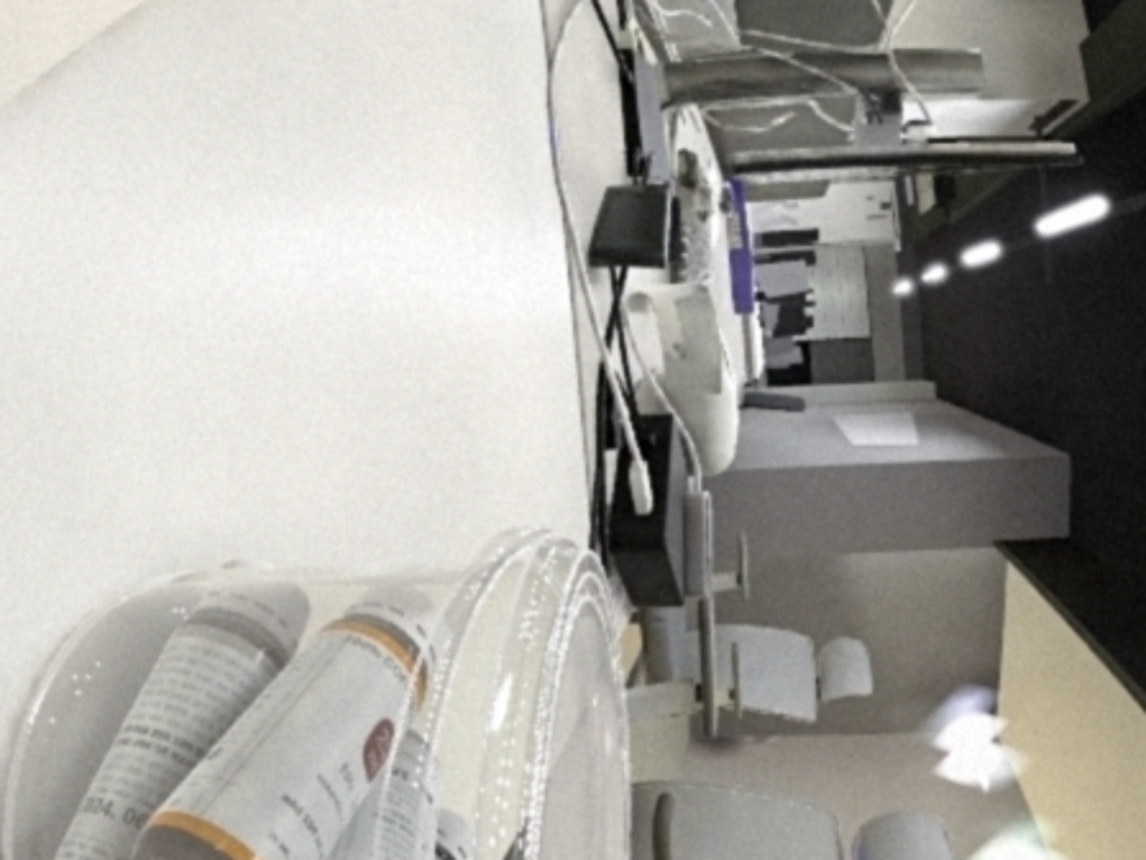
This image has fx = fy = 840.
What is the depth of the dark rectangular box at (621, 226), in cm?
57.5
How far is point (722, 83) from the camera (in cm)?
90.6
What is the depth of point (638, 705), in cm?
173.3
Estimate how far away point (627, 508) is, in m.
0.566
